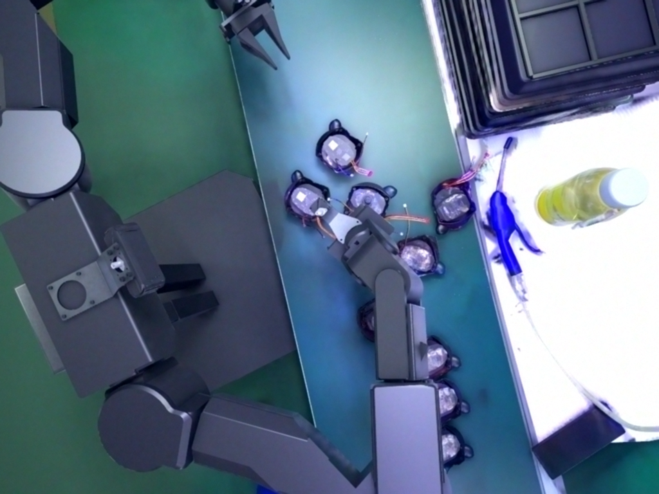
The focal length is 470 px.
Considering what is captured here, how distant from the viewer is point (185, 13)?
1.747 meters

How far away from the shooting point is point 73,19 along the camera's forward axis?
5.778 ft

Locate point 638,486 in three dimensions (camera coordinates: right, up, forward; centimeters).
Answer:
(59.9, -46.4, 91.1)

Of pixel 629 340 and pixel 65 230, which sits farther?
pixel 629 340

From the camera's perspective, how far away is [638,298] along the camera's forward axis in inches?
35.89

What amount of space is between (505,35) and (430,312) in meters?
0.515

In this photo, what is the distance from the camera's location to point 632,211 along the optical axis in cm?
91.6

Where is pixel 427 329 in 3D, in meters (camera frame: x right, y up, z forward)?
(0.195, -0.163, 0.934)

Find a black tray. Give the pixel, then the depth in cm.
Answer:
(463, 37), 80.3 cm

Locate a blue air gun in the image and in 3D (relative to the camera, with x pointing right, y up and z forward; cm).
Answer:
(499,224), at (32.7, 4.3, 90.4)

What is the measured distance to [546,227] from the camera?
0.921 meters

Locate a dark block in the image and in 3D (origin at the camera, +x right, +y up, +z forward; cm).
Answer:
(600, 431), at (51.4, -35.2, 89.4)

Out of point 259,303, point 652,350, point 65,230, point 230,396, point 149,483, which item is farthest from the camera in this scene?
point 149,483

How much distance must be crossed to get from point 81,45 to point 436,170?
1525mm

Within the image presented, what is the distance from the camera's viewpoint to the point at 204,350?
1.462 meters

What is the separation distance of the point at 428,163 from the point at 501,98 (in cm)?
27.9

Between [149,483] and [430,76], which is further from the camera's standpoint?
[149,483]

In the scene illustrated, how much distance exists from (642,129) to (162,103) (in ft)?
4.952

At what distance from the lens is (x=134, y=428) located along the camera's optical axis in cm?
62.7

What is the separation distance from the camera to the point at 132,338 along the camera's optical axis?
62.7 cm
